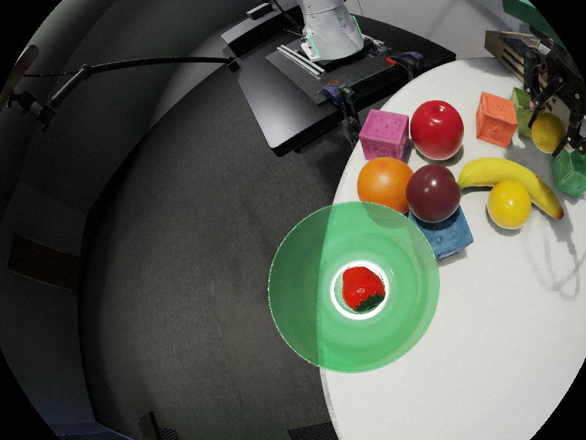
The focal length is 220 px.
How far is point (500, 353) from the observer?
13.8cm

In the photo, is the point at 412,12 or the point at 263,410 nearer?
the point at 412,12

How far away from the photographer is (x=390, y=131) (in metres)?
0.24

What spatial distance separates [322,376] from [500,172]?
32.8cm

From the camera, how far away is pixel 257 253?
1.60 metres

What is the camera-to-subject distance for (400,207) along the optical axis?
209mm

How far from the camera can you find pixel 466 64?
27.2 centimetres

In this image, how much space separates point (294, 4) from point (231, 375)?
233.8 centimetres

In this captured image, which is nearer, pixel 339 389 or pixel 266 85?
pixel 339 389

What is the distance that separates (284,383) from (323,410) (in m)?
0.32

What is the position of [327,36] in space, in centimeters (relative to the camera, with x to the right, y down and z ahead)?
(8.4, -45.6, 41.1)

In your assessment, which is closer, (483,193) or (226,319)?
(483,193)

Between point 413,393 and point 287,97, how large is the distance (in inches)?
26.24

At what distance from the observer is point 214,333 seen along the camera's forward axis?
1508 mm

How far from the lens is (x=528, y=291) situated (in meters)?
0.14

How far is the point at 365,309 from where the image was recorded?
0.20 m

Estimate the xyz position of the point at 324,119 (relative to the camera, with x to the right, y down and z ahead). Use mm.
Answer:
(71, -227, 461)

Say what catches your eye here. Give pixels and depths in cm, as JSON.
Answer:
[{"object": "dark red plum", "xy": [426, 200], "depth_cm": 15.8}, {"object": "yellow banana", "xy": [470, 175], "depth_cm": 19.9}, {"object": "toy apple", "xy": [438, 132], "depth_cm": 20.2}, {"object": "green bowl", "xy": [305, 325], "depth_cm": 20.9}, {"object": "pink cube", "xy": [389, 137], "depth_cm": 23.8}, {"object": "orange cube", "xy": [499, 133], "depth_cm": 19.4}]
